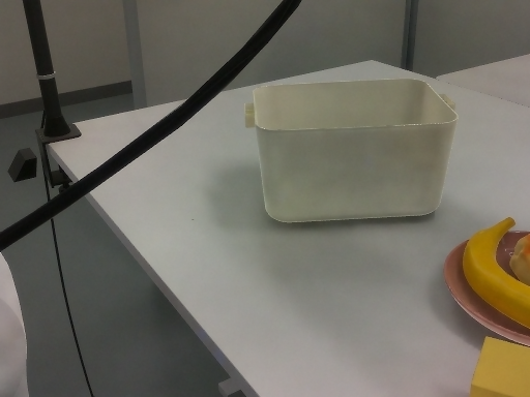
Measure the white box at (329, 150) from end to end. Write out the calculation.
Actual size: about 23.1 cm
Endpoints: (258, 154), (452, 144)
Size in pixels = sqrt((452 - 258)^2 + (154 - 144)^2) = 194 px
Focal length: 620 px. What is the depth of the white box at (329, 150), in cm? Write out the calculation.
Distance = focal length * actual size / size in pixels = 620 * 23.1 / 194 = 73.8 cm
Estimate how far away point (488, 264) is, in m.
0.623
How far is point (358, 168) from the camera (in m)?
0.742
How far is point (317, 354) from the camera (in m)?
0.573
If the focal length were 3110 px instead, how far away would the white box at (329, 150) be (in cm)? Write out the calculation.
Distance = focal length * actual size / size in pixels = 3110 * 23.1 / 194 = 370.3 cm
